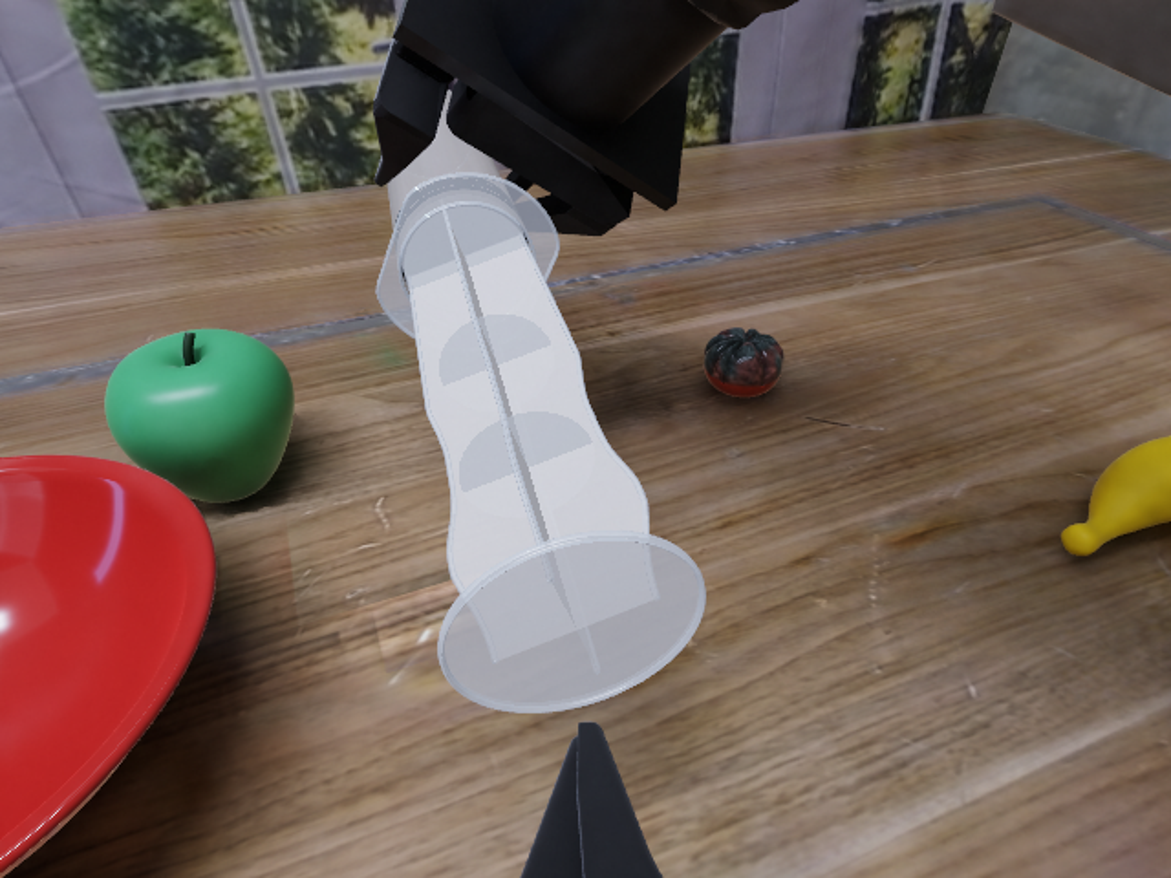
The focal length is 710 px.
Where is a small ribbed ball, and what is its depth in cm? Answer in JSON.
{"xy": [729, 353], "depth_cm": 35.7}
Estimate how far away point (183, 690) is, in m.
0.23
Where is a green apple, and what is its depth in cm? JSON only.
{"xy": [244, 392], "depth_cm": 27.2}
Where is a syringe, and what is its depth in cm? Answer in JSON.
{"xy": [575, 621], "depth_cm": 12.8}
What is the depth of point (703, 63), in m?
0.71
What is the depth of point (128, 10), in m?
0.52
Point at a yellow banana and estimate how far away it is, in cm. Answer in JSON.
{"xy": [1144, 500], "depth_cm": 27.5}
